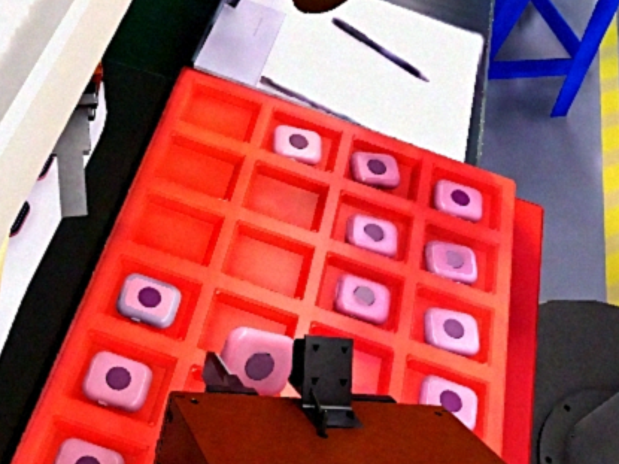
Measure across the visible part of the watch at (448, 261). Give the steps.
True size ≈ 4.6 cm
Edges: (425, 257), (477, 267)
Apparent size = √((477 - 425)² + (267 - 257)²) = 53 px
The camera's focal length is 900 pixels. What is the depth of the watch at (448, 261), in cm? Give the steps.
Depth = focal length · true size / apparent size = 900 · 4.6 / 53 = 78.1 cm
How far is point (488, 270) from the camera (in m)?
0.791
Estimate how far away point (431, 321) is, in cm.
73.5
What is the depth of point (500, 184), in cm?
85.0
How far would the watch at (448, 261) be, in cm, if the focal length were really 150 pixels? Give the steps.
Depth = focal length · true size / apparent size = 150 · 4.6 / 53 = 13.0 cm
